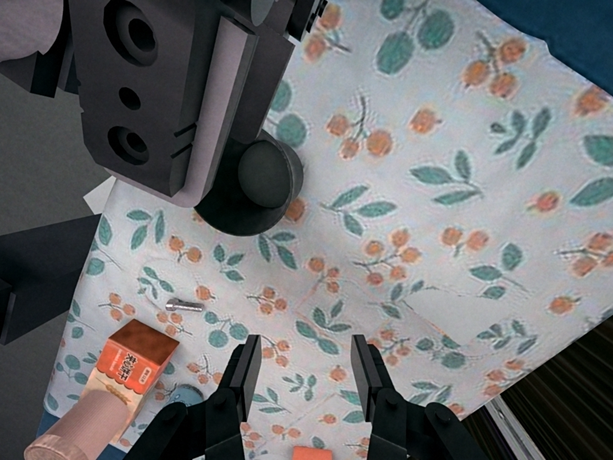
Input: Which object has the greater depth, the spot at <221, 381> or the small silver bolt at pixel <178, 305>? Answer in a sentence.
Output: The more distant is the small silver bolt at pixel <178, 305>.
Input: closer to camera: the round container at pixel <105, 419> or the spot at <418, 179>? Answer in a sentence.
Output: That's the spot at <418, 179>.
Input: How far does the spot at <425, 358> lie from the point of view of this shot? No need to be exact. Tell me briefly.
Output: Maybe 32 cm.
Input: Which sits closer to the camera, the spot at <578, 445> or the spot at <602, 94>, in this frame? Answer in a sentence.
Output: The spot at <602, 94> is in front.
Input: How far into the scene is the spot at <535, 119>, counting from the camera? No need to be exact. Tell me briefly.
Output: Estimated at 22 cm.
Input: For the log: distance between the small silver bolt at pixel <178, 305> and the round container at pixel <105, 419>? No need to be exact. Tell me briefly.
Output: approx 20 cm
